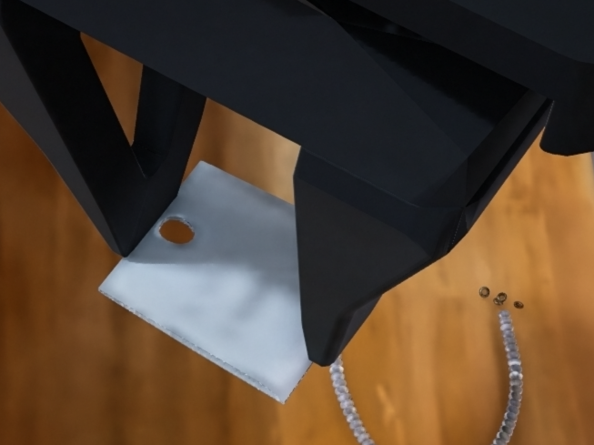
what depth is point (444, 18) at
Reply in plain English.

About 164mm.

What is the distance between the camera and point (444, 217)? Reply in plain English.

Roughly 182mm.

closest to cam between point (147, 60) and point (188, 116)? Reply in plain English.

It's point (147, 60).

